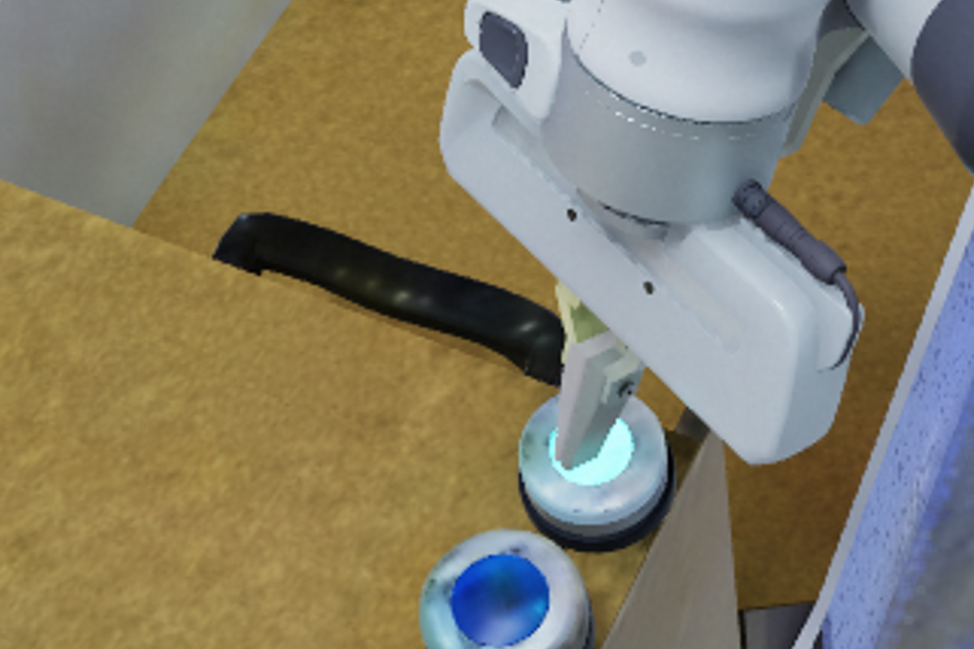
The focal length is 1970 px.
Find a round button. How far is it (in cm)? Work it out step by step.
Position in the image: (480, 601)
Endpoints: (452, 601), (549, 601)
Size in the image = 549 - 452 = 97 px
Actual size: about 4.0 cm
Distance from the camera = focal length * actual size / size in the image = 1970 * 4.0 / 97 = 81.2 cm
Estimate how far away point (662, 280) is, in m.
0.724
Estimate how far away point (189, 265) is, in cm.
95.9
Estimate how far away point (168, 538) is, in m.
0.881
